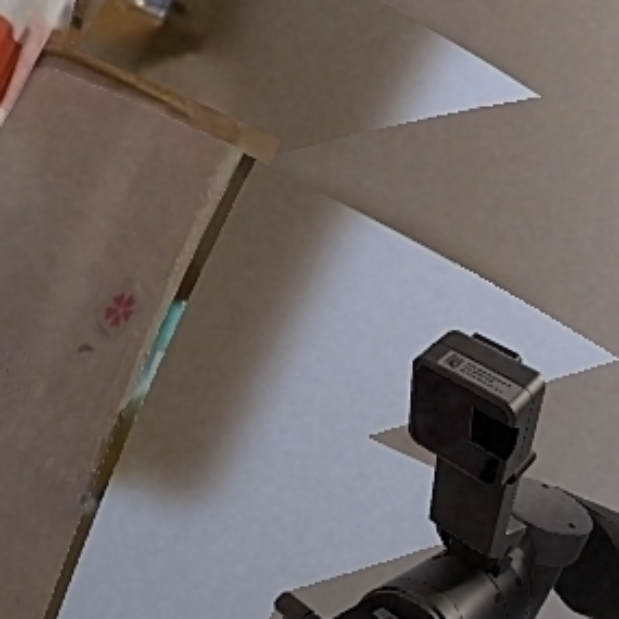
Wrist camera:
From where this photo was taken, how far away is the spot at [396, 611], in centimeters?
Its depth is about 27.5 centimeters.

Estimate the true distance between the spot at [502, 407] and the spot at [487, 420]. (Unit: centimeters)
Around 2.5 centimeters.

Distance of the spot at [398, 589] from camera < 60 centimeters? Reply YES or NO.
YES

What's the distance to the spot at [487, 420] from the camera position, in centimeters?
It's about 24.1 centimeters away.

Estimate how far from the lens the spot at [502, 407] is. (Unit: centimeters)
About 21.7 centimeters from the camera.

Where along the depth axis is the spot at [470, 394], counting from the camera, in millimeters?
Its depth is about 225 millimeters.

